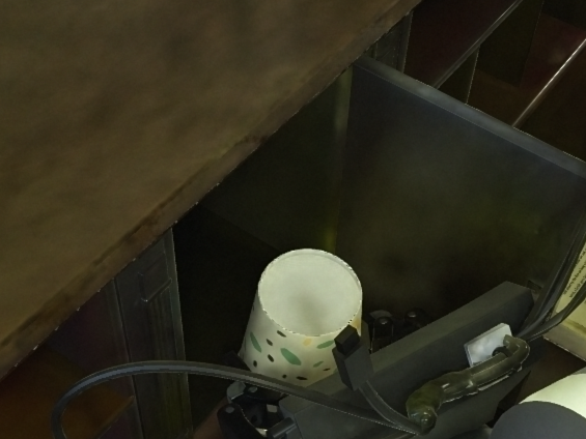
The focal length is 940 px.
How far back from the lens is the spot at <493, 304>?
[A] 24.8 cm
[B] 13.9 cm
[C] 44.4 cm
[C] 44.4 cm

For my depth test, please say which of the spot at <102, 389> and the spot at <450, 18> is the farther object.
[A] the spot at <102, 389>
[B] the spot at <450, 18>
[B] the spot at <450, 18>

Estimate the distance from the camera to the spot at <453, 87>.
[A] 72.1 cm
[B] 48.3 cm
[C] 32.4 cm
[A] 72.1 cm

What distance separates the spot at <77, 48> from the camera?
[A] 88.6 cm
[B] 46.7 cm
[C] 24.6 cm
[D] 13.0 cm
[B] 46.7 cm

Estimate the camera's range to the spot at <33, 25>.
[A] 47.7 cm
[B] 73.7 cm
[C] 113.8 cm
[A] 47.7 cm

